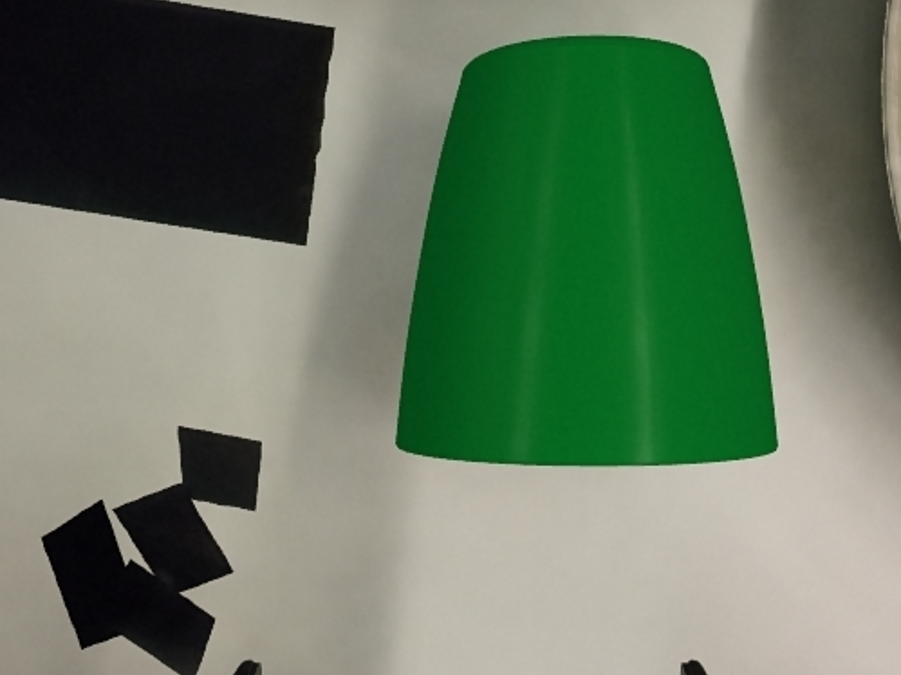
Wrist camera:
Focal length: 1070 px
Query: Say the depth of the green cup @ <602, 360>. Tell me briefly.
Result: Approximately 183 millimeters.
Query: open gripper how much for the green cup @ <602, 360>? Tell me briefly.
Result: I'd put it at 63 millimeters.
